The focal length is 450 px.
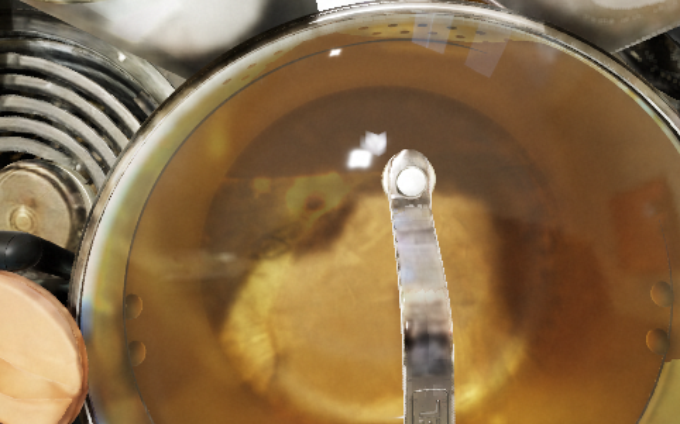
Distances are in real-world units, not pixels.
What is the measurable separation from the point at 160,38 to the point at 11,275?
0.088 m

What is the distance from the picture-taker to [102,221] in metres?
0.149

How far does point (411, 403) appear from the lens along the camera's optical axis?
10.1cm

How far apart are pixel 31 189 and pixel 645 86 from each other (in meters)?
0.314

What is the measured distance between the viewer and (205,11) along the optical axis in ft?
0.368

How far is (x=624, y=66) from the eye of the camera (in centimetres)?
13.7

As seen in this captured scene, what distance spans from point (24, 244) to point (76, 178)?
0.149m

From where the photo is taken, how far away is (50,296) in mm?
144

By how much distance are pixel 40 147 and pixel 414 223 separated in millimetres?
252

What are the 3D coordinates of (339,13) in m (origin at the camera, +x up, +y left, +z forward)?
(0.059, 0.000, 0.139)

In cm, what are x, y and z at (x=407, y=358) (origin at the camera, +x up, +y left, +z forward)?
(-3.3, -1.5, 10.0)

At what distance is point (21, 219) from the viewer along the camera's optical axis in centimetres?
28.3

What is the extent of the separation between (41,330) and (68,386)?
0.020m

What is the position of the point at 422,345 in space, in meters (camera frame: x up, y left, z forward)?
(-0.030, -0.019, 0.100)

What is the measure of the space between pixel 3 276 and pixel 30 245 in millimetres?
12

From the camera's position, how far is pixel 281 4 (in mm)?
145

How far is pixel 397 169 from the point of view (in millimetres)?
126

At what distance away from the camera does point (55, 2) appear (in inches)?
3.59
